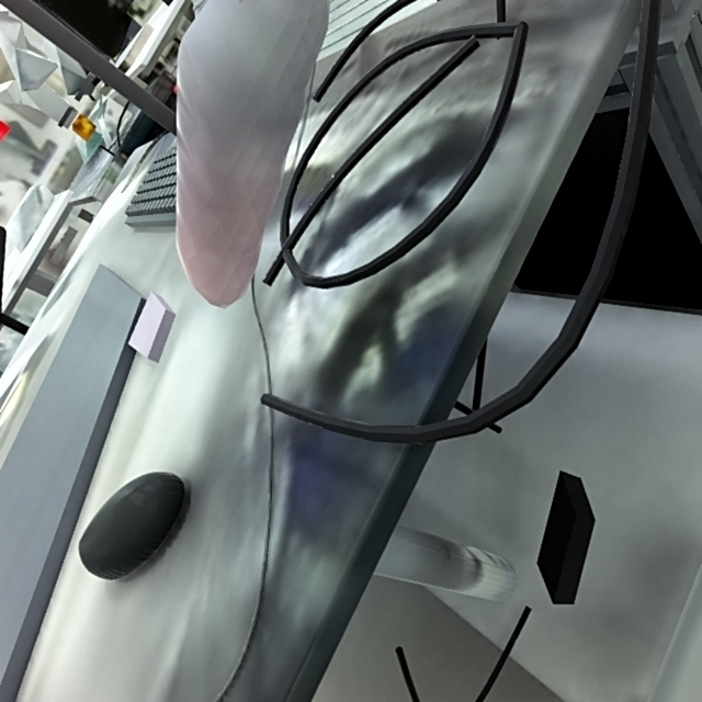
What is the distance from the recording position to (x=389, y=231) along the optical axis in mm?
300

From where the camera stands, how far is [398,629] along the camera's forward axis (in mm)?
1096

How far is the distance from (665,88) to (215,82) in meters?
0.355

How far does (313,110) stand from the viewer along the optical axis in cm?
47.6

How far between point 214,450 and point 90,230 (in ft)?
3.284

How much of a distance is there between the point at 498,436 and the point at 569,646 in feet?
0.707

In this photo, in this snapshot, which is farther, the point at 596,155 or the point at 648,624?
the point at 596,155

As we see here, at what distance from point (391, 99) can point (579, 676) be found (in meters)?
0.501

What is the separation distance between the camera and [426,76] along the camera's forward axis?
350 millimetres

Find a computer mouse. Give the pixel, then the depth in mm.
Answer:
(138, 524), 313 mm

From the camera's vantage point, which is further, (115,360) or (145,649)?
(115,360)

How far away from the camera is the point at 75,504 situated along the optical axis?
1.479 ft

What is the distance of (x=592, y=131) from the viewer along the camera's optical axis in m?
1.006

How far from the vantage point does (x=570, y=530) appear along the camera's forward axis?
1.147 ft

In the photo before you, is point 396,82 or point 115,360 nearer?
point 396,82

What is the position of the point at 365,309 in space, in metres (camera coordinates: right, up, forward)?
(0.008, 0.023, 0.284)

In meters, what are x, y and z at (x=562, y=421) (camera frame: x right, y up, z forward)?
(0.227, -0.076, 0.536)

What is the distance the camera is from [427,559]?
406 mm
